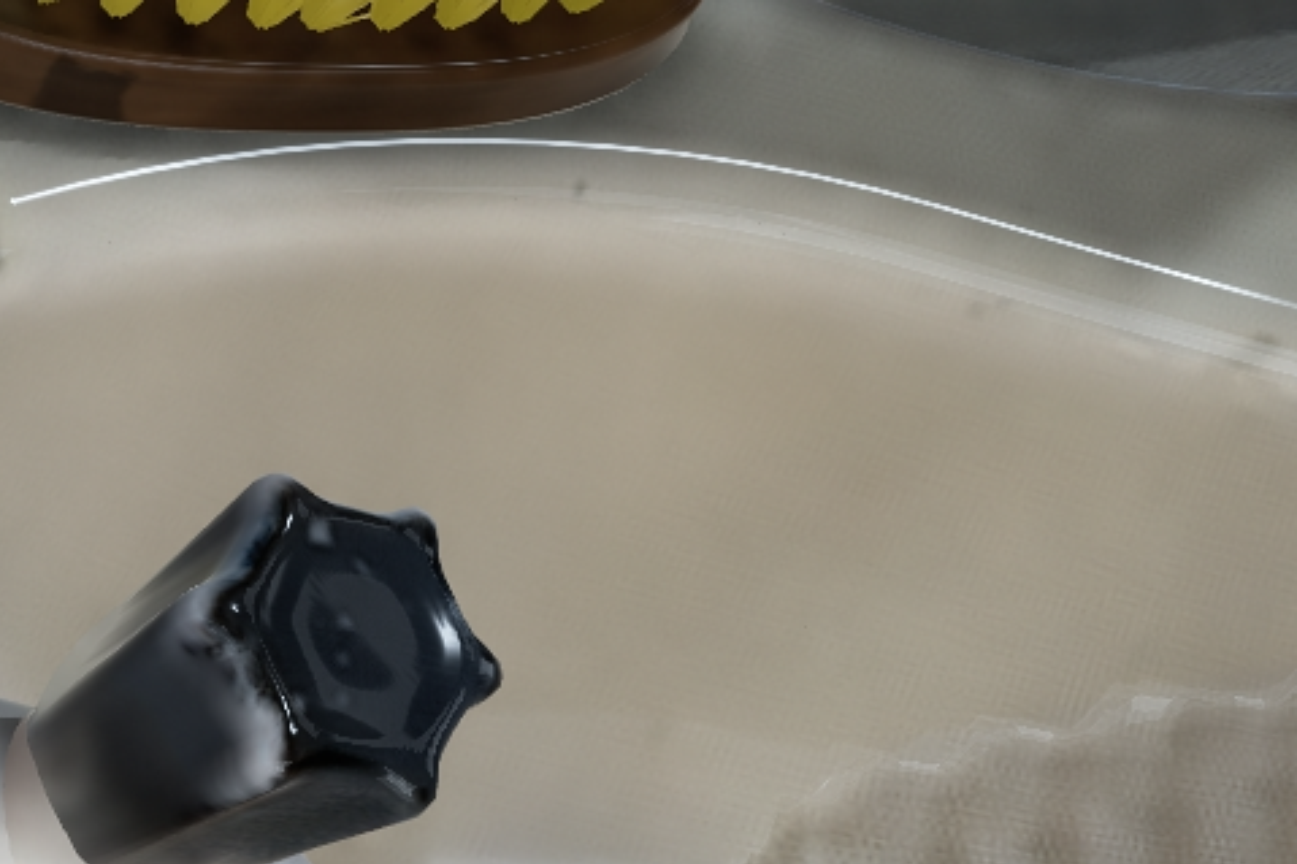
<question>Along its longest axis, how long is the white tap at (x=266, y=662)?</question>
<answer>about 38 mm</answer>
<question>What is the depth value of the white tap at (x=266, y=662)?</question>
<answer>about 443 mm</answer>
<question>Please work out how wide the white tap at (x=266, y=662) is.</question>
<answer>about 27 mm</answer>
